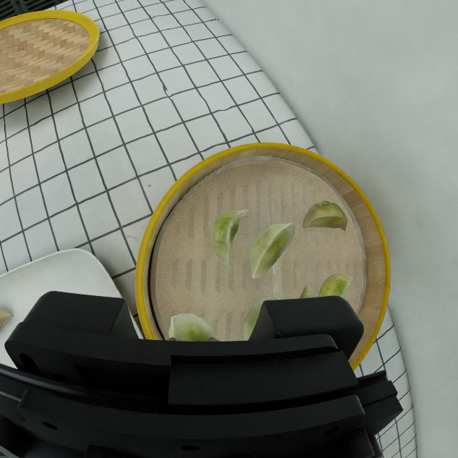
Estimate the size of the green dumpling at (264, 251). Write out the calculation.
Real size ≈ 5.4 cm
Endpoints: (251, 269), (286, 223)
Apparent size = √((286 − 251)² + (269 − 223)²) = 58 px
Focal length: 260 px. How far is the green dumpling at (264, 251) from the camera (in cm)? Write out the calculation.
Distance = focal length × real size ÷ apparent size = 260 × 5.4 ÷ 58 = 24.2 cm
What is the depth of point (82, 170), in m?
0.290
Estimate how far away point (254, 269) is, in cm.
23.4
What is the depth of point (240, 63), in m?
0.344
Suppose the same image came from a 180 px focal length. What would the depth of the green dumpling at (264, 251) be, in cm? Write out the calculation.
Distance = focal length × real size ÷ apparent size = 180 × 5.4 ÷ 58 = 16.8 cm
